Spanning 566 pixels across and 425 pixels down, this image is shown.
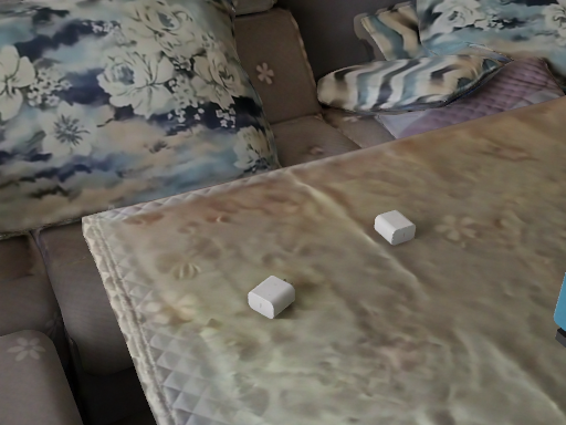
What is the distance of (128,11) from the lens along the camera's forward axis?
1.592 metres

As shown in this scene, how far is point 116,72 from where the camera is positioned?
1.556 meters

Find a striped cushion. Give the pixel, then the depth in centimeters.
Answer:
(404, 94), 190.8 centimeters

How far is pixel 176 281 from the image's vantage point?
2.925 feet

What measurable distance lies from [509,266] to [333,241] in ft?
0.801

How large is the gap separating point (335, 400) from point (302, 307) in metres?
0.152

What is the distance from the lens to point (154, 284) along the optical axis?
0.886 meters

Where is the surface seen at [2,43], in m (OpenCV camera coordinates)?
(-0.635, -0.382, 1.519)

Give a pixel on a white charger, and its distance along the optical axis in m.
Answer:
(402, 231), 0.951 m

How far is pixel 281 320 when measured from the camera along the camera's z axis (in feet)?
2.724

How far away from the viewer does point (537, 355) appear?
782 millimetres

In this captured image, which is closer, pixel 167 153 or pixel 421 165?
pixel 421 165

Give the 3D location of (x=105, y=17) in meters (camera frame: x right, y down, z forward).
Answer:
(-0.416, -0.457, 1.571)

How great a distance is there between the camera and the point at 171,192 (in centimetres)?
159.4

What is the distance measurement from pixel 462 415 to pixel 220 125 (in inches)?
42.18

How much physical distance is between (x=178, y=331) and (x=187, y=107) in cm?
88.3

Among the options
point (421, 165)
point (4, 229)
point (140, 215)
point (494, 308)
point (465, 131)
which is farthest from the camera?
point (4, 229)

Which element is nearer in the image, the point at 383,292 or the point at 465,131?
the point at 383,292

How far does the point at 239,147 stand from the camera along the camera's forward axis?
164.0cm
